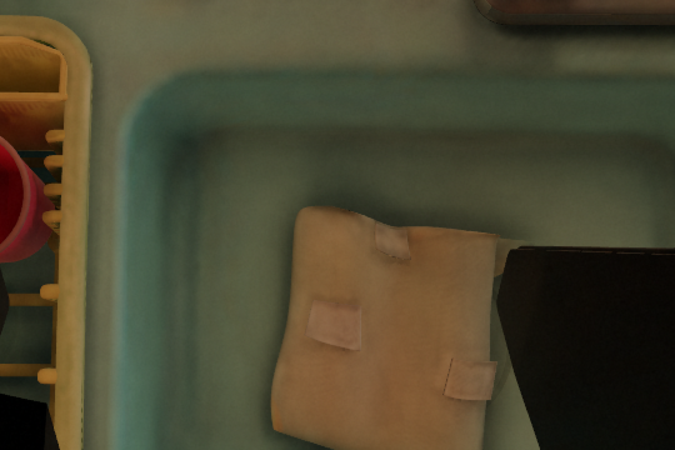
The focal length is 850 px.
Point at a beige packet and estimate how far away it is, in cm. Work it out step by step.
Pixel: (370, 325)
Endpoints: (287, 320), (489, 354)
Size in pixels = √((489 − 287)² + (354 − 320)²) = 205 px
Physical size ≈ 7.2 cm
Depth = focal length × physical size ÷ size in pixels = 850 × 7.2 ÷ 205 = 29.9 cm
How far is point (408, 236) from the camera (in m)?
0.30
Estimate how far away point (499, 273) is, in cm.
30.8
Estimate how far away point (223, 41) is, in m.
0.27
